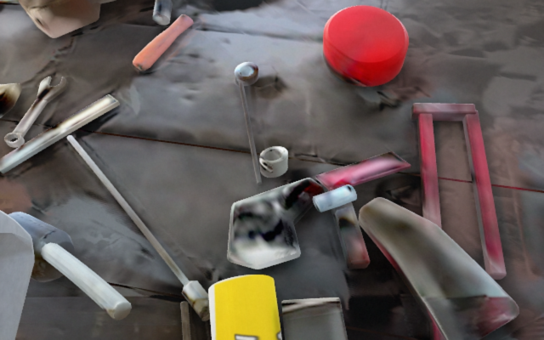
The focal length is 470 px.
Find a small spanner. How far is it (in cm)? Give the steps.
Position in the image: (33, 111)
Endpoints: (7, 144), (52, 86)
Span in pixels = sqrt((52 - 7)^2 + (144 - 86)^2) = 73 px
Physical span: about 8.5 cm
Distance from the camera = focal length * physical span / span in pixels = 470 * 8.5 / 73 = 54.7 cm
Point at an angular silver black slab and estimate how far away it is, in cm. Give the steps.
Position in the image: (255, 217)
Endpoints: (265, 192), (287, 260)
Span in pixels = sqrt((287 - 265)^2 + (260 - 192)^2) = 71 px
Physical span: about 6.8 cm
Distance from the camera = focal length * physical span / span in pixels = 470 * 6.8 / 71 = 45.0 cm
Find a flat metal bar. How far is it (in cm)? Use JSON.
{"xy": [93, 109], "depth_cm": 53.4}
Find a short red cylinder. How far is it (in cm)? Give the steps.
Position in the image: (354, 44)
Endpoints: (323, 45), (407, 45)
Span in pixels = 407 - 323 = 84 px
Physical span: about 9.3 cm
Distance from the camera = focal length * physical span / span in pixels = 470 * 9.3 / 84 = 52.0 cm
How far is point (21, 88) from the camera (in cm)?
55.0
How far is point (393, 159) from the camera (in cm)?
47.2
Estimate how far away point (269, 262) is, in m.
0.42
